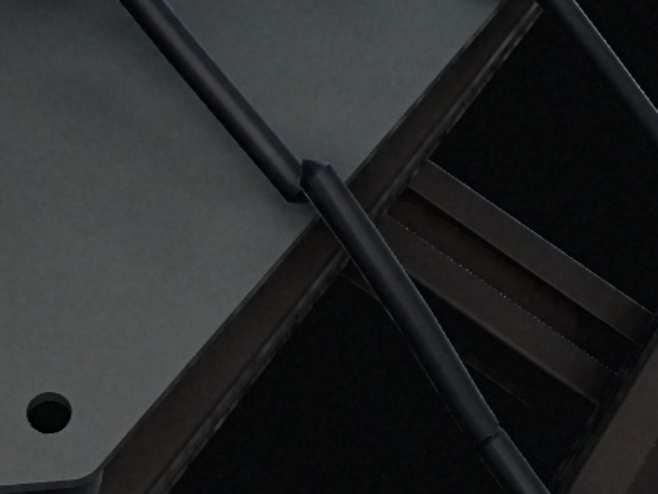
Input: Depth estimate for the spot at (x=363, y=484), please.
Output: 21.7 centimeters
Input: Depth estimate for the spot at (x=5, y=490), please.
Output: 14.5 centimeters
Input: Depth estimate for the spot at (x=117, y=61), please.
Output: 16.9 centimeters
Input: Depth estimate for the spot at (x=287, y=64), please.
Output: 17.3 centimeters
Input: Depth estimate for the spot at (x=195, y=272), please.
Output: 15.8 centimeters
